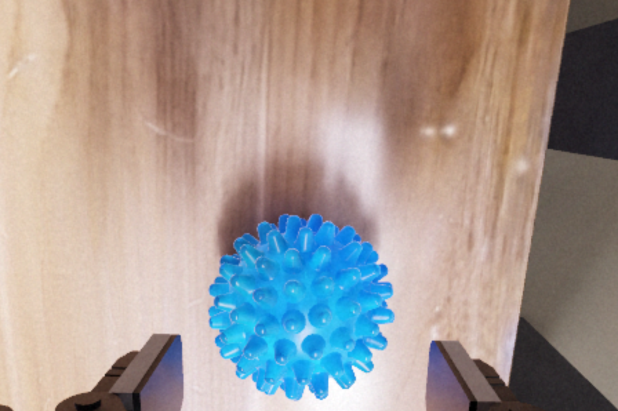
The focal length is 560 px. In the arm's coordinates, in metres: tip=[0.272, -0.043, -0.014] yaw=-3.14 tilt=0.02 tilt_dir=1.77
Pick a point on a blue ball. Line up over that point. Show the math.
Blue ball: at (275, 306)
Spot straight below the gripper: (305, 333)
Error right in the image ≈ -0.010 m
Error up in the image ≈ 0.008 m
Image right, in the arm's axes = (cos(yaw), sin(yaw)) = (cos(-3.14), sin(-3.14)) = (-1.000, -0.002)
Image up, in the arm's axes = (-sin(yaw), cos(yaw)) = (0.002, -1.000)
Move = error right × image right + error up × image up = -0.010 × (-1.000, -0.002) + 0.008 × (0.002, -1.000) = (0.010, -0.008) m
Goal = tip + move = (0.272, -0.043) + (0.010, -0.008) = (0.282, -0.051) m
Distance to move = √(0.010² + (-0.008)²) = 0.013 m
Lined up already (within 0.02 m)? 0.013 < 0.02, so yes
